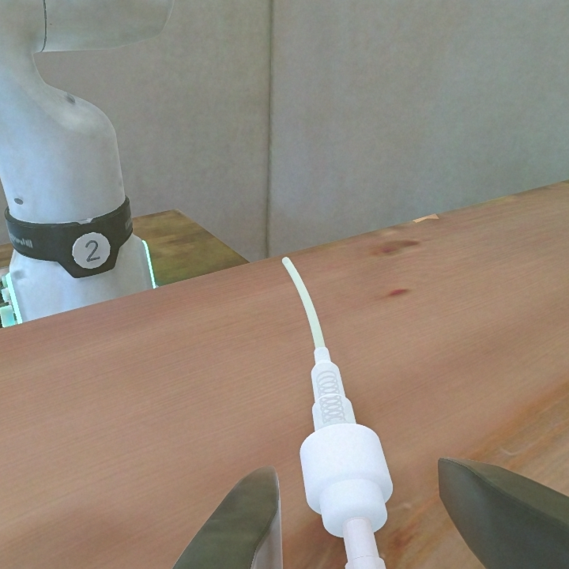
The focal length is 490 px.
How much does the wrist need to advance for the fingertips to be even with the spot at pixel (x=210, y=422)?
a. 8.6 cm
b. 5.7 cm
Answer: b
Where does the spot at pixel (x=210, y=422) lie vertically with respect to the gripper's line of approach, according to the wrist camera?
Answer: 0.6 cm up
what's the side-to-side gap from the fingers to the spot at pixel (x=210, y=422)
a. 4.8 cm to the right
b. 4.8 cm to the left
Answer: b
